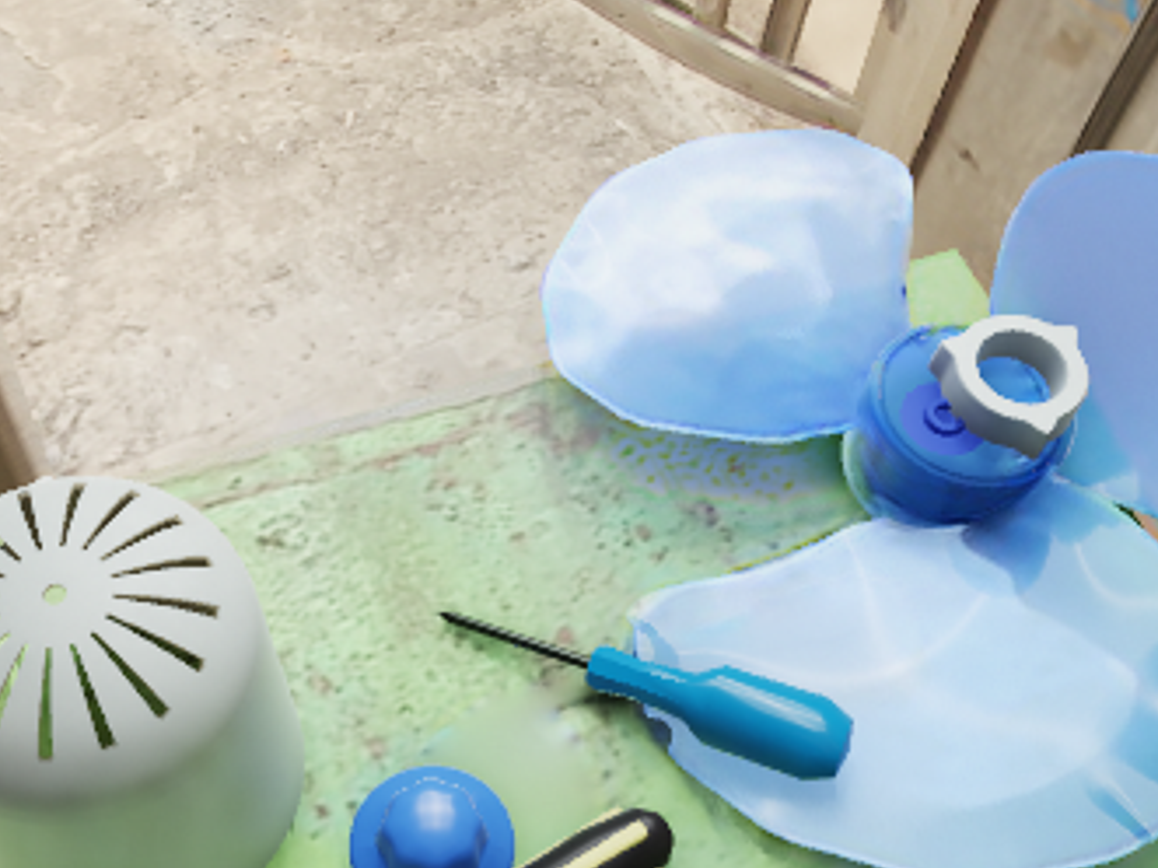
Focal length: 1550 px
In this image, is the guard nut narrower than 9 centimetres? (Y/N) Y
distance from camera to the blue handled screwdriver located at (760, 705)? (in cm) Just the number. 51.4
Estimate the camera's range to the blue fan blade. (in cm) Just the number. 53.3
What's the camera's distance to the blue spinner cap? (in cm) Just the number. 49.6
